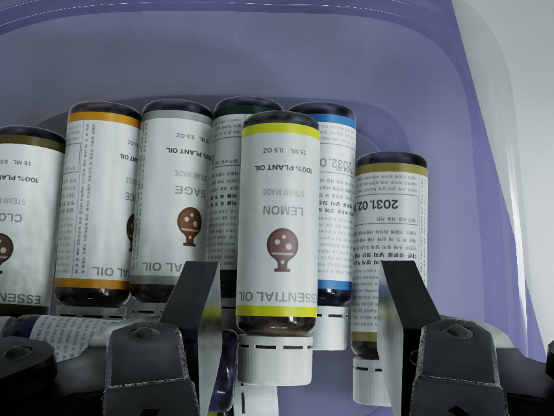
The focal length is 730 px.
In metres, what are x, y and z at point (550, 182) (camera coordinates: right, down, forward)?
(0.097, -0.009, 0.257)

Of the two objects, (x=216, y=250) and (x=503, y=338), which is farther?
(x=216, y=250)

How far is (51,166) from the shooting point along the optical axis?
0.233m

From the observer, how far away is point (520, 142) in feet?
0.851

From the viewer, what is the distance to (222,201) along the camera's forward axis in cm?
23.0

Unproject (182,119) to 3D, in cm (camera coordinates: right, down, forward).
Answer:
(-3.0, -2.8, 23.2)

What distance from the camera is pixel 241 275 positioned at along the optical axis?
0.209 m

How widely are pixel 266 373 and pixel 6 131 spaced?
0.367 ft

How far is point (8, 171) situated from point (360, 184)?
0.362 ft

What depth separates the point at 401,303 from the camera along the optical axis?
135mm

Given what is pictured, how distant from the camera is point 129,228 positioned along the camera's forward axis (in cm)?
23.4

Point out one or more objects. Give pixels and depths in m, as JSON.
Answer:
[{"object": "white bottle", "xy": [294, 164], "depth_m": 0.209}]

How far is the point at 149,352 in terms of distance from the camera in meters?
0.111

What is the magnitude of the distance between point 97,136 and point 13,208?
1.33 inches

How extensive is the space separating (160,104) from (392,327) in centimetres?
12.6

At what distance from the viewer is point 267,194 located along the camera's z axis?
0.680 feet

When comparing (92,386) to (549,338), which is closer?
(92,386)

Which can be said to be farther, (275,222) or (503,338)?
(275,222)
